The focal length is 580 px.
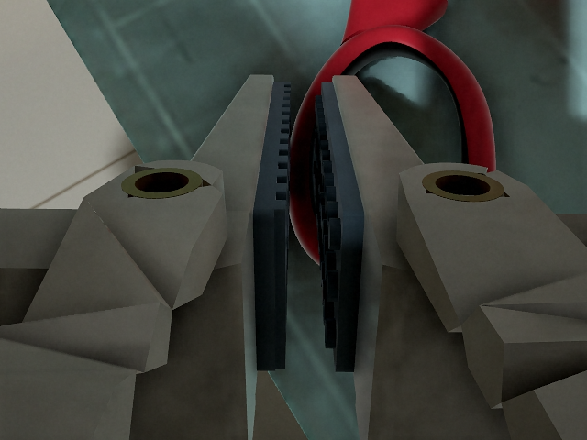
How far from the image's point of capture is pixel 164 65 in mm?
125

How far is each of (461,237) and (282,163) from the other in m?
0.031

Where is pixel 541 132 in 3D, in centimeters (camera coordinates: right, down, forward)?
(5.1, -1.8, 12.0)

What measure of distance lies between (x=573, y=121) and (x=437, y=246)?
10.0 cm

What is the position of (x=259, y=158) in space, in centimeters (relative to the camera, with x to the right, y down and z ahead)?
(-0.4, -0.7, 6.5)

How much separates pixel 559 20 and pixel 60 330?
131 mm

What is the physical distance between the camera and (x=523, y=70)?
0.408ft

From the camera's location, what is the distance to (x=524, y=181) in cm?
11.8

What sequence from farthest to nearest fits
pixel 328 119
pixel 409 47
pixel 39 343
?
pixel 409 47
pixel 328 119
pixel 39 343

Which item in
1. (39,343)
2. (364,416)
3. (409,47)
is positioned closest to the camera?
(39,343)

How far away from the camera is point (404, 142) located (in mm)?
69

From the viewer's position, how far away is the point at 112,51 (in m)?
0.126

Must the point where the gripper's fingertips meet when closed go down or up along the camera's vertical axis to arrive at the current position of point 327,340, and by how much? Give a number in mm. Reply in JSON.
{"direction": "down", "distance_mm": 28}

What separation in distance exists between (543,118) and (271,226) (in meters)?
0.089

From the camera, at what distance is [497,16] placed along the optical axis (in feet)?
0.420

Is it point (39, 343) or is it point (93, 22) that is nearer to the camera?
point (39, 343)

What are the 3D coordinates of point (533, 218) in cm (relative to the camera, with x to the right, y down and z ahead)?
(1.6, 0.0, 3.9)

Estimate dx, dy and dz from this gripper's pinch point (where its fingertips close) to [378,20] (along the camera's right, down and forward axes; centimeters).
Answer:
(1.5, -2.3, 0.8)

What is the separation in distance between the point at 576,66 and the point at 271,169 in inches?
3.61

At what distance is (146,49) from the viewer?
0.126 metres

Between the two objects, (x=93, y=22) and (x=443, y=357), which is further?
(x=93, y=22)

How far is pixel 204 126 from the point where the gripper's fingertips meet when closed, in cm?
2.6

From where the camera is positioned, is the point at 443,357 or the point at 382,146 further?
the point at 382,146

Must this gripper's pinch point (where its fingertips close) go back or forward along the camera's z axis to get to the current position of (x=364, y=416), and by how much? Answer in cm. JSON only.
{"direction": "back", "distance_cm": 5.2}

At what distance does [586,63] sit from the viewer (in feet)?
0.409

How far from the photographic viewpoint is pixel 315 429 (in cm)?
10.5
